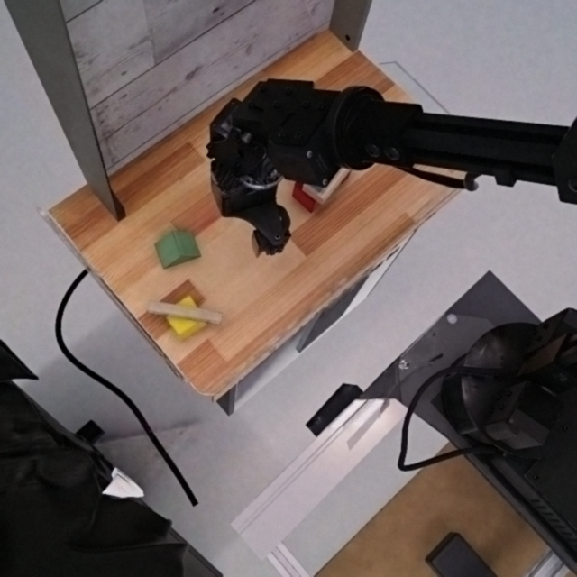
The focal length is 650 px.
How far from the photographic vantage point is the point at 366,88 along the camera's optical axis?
35.7cm

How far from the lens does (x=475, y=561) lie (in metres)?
0.907

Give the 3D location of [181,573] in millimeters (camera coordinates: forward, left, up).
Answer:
(611, 101, -270)

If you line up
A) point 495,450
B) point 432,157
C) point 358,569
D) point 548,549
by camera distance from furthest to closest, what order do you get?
point 358,569
point 548,549
point 495,450
point 432,157

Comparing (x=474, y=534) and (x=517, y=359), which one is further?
(x=474, y=534)

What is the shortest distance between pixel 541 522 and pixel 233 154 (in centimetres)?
40.4

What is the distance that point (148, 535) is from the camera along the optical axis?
1.984 feet

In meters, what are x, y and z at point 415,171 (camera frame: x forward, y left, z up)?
(0.405, -0.079, 0.073)

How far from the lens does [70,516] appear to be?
57.0cm

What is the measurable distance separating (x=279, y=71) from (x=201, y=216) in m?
0.198

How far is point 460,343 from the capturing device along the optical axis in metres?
0.604

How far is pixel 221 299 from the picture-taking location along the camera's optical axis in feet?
2.109

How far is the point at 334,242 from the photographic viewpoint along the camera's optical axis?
0.672 meters

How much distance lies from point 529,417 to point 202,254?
1.142 ft

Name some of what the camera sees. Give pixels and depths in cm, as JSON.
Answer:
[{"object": "long rectangular block", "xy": [188, 315], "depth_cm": 59.4}]

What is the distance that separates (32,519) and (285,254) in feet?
1.115

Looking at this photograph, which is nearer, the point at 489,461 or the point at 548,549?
the point at 489,461

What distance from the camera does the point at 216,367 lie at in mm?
622
